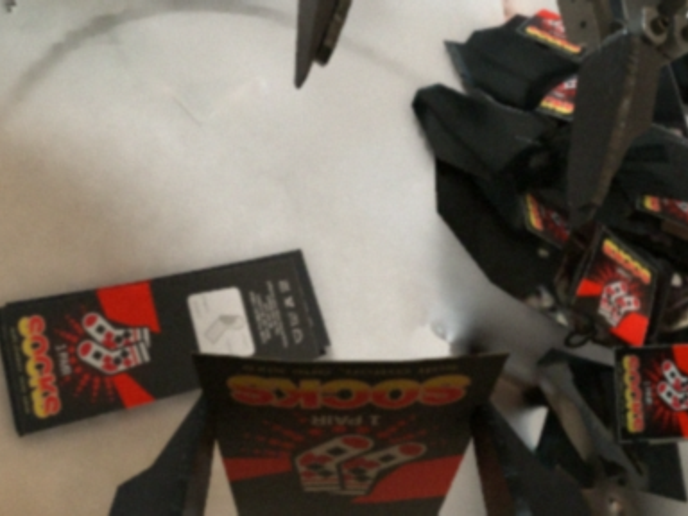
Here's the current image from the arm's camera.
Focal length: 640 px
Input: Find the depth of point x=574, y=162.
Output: 191 mm.
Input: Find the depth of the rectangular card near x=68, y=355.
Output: 323 mm.
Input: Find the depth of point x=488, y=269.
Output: 489 mm.
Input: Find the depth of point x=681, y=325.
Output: 534 mm.
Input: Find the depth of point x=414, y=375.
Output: 133 mm.
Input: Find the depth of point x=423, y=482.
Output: 183 mm.
